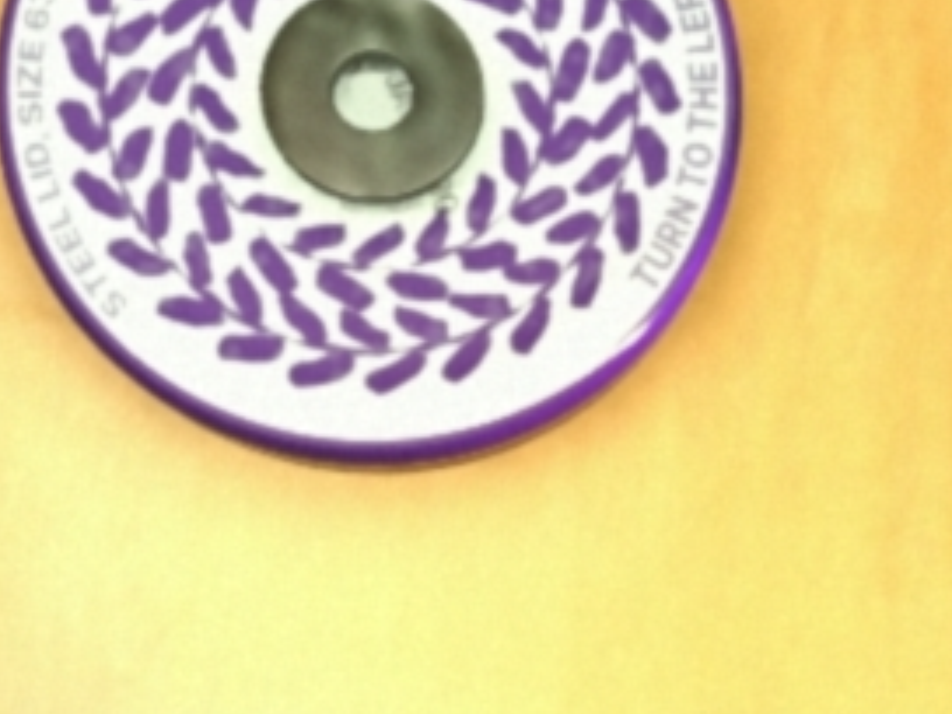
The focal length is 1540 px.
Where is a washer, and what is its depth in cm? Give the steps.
Pixel: (299, 99)
Endpoints: (259, 94), (485, 94)
Apparent span = 485 − 259 = 226 px
Physical span ≈ 1.9 cm
Distance from the camera = focal length × physical span / apparent span = 1540 × 1.9 / 226 = 12.9 cm
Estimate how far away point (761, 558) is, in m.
0.143
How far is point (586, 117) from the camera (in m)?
0.136
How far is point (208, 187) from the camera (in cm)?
13.4
